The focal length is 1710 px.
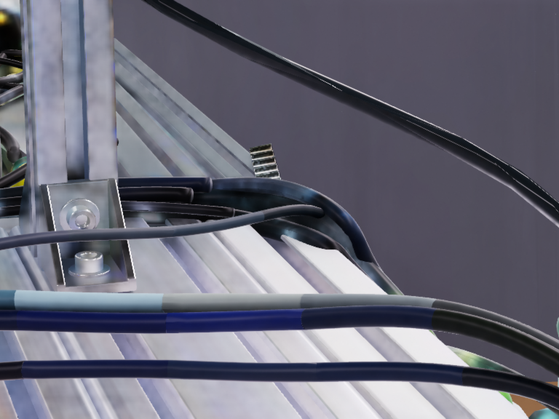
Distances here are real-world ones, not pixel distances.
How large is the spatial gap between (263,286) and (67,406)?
0.133 metres

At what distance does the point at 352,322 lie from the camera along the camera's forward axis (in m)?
0.496

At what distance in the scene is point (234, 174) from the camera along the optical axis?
37.55 inches

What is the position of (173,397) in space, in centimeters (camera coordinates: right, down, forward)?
(-3.3, 5.9, 53.3)

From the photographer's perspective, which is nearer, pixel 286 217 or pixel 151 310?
pixel 151 310

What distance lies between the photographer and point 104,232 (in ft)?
1.981

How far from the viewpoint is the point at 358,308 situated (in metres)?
0.496

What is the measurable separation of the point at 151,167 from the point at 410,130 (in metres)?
0.543

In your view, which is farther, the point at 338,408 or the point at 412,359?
the point at 412,359

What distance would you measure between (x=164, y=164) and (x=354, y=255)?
0.352m

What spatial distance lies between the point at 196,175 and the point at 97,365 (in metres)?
0.455

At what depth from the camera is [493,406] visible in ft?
1.663

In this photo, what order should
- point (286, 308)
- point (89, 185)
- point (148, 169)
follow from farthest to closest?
point (148, 169)
point (89, 185)
point (286, 308)

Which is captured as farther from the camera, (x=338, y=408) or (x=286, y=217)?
(x=286, y=217)

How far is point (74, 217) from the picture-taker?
623 mm

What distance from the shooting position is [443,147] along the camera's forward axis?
1.414 feet

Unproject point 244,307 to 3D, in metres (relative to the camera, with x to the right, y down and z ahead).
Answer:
(-0.011, 0.030, 0.523)

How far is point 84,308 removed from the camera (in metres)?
0.529

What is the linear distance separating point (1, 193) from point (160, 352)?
18.0 centimetres

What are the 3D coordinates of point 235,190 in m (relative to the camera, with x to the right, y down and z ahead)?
(-0.018, -0.008, 0.716)

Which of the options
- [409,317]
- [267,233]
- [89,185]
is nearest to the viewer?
[409,317]

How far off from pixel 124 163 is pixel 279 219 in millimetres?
301

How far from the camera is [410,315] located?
0.483 m
